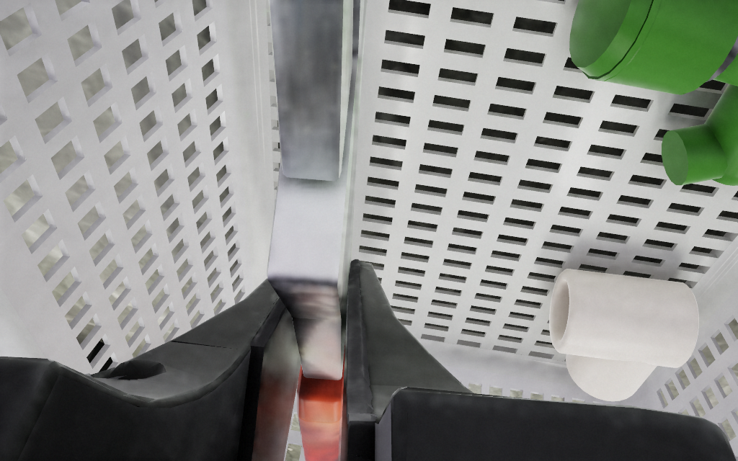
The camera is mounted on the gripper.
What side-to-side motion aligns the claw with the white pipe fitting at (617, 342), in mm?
101 millimetres to the right
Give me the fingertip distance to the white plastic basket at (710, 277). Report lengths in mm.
177 millimetres
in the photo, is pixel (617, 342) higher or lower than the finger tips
lower
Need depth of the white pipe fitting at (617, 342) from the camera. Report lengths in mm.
227 millimetres
